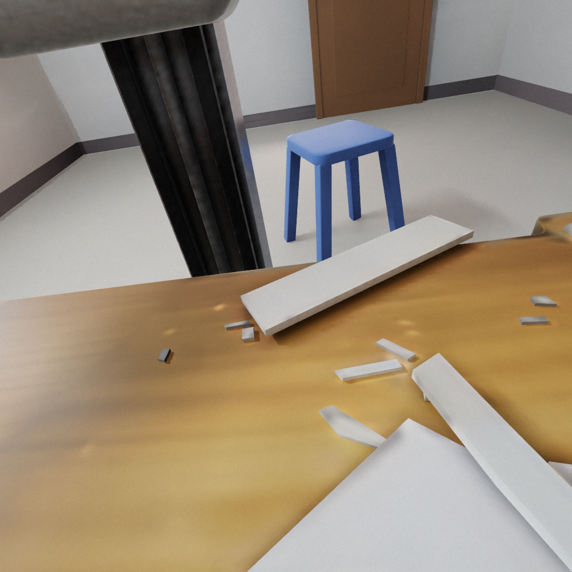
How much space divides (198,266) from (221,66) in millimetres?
218

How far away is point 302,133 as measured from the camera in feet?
4.177

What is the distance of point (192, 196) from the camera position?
0.385m

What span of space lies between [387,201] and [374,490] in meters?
1.303

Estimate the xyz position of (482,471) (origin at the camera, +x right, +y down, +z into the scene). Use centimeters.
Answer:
(3.9, 3.7, 6.8)

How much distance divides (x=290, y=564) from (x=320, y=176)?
1.123m

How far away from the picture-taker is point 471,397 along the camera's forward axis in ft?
0.234

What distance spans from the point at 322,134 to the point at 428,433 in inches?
51.20

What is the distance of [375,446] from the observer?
77 mm

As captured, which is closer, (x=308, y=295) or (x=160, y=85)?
(x=308, y=295)

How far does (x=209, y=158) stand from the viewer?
35.9cm

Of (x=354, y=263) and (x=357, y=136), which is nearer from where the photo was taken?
(x=354, y=263)

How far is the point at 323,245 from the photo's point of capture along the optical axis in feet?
4.002

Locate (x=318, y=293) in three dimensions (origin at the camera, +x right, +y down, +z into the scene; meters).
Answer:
(0.011, 0.003, 0.113)

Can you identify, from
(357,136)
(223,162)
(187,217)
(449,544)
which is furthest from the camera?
(357,136)

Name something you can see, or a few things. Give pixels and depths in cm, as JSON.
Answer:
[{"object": "wide white foam strip", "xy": [289, 298], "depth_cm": 11.3}]

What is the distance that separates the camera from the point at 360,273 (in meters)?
0.119

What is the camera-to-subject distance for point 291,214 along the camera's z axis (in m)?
1.461
